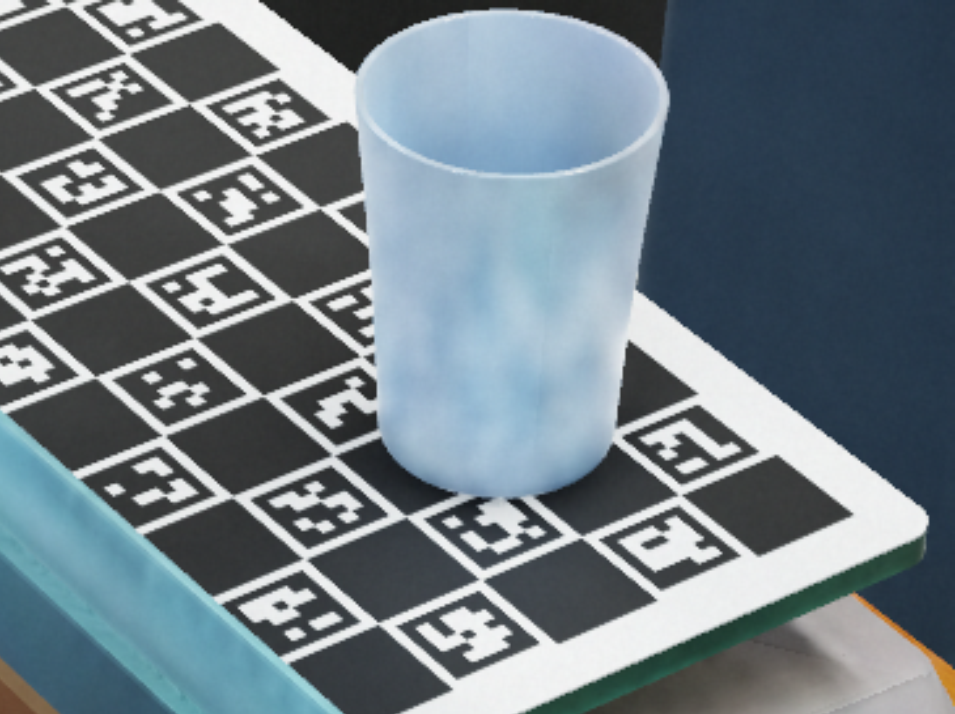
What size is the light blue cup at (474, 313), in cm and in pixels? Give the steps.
Physical size ≈ 7.8 cm
Endpoints: (446, 488), (525, 10)
Size in the image = √((525 - 446)² + (488 - 10)²) = 484 px
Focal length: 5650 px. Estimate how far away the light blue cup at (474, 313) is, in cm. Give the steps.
Depth = focal length · physical size / size in the image = 5650 · 7.8 / 484 = 91.1 cm
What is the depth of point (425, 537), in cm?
90.3
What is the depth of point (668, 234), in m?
1.872
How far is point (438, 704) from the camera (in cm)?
86.9
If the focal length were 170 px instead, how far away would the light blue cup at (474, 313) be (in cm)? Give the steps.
Depth = focal length · physical size / size in the image = 170 · 7.8 / 484 = 2.7 cm
